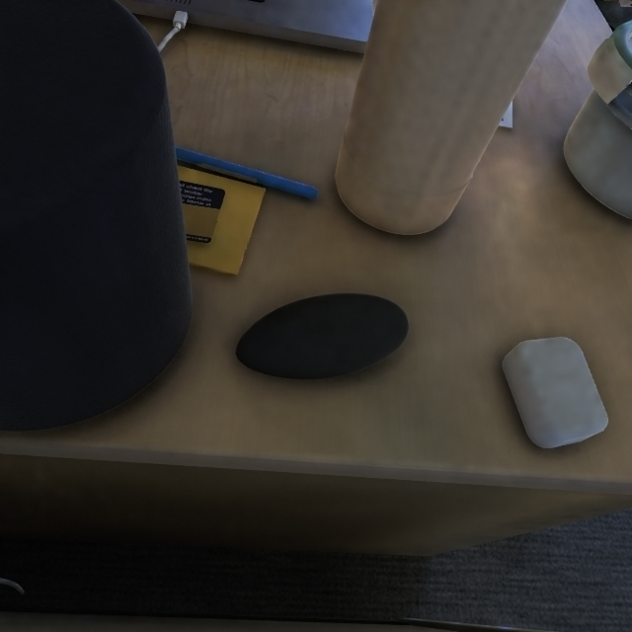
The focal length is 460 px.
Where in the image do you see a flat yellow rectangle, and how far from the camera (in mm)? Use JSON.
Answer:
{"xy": [222, 247], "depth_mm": 294}

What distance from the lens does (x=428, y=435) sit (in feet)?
0.819

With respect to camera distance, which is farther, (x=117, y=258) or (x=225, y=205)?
(x=225, y=205)

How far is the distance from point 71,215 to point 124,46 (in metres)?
0.060

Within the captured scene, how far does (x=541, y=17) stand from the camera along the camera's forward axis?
20.8cm

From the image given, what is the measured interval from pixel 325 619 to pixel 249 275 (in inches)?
27.72

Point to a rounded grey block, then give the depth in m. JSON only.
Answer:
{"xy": [567, 399], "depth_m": 0.247}

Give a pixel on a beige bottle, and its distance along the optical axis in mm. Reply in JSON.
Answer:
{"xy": [466, 84], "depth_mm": 229}

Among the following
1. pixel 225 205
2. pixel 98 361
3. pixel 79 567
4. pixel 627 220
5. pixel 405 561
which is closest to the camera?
pixel 98 361

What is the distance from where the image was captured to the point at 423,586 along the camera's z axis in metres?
0.894

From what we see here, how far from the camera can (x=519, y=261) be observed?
0.330 metres

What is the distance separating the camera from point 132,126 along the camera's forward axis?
0.421ft

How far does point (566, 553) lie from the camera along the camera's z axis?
0.966 metres

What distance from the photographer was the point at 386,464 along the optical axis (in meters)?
0.238

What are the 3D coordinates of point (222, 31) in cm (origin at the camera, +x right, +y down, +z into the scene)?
(-8.9, -27.0, 43.4)

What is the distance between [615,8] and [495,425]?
0.658 meters

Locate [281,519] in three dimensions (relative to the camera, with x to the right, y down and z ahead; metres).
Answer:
(-0.043, 0.254, 0.570)

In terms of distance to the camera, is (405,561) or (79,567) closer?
(79,567)

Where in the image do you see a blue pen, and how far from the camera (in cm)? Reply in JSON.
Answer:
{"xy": [235, 168], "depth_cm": 32.7}

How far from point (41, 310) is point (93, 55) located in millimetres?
78

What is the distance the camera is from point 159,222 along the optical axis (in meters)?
0.161
